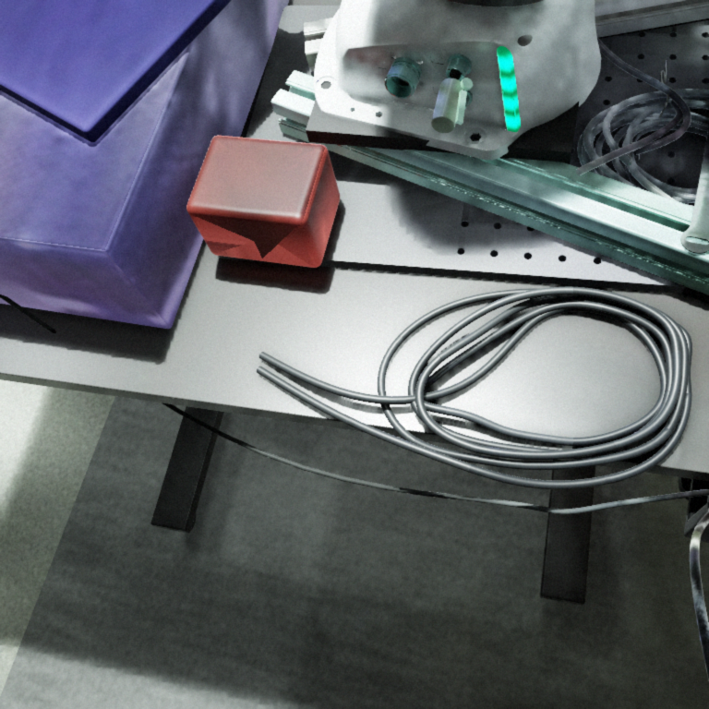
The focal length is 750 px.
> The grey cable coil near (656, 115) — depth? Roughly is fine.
60 cm
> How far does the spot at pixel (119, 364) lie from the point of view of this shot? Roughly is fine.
60 cm
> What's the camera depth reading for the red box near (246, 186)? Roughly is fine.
56 cm
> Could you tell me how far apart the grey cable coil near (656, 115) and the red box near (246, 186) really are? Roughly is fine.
33 cm
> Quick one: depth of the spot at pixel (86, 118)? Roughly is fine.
53 cm
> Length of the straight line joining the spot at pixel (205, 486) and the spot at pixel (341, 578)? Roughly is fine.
34 cm
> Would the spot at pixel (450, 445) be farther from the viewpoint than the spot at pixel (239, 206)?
yep
